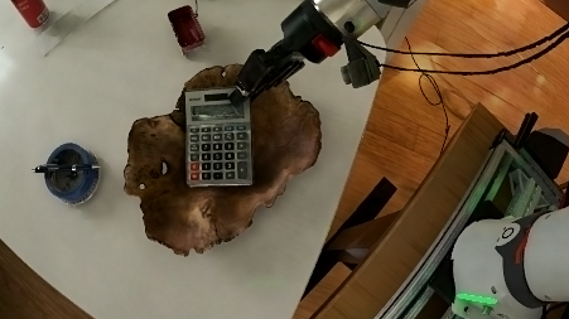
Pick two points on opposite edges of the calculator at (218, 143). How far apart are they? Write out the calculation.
True span ≈ 14.5 cm
Opposite edges: (218, 87), (219, 186)
Span in the image = sqrt((219 - 218)^2 + (186 - 87)^2) = 99 px
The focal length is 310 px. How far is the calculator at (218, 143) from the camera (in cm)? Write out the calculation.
Distance = focal length * true span / span in the image = 310 * 14.5 / 99 = 45.4 cm
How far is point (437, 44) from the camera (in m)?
1.564
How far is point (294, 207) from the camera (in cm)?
47.2
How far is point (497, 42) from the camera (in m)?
1.649
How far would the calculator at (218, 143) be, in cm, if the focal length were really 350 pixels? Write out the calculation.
Distance = focal length * true span / span in the image = 350 * 14.5 / 99 = 51.3 cm
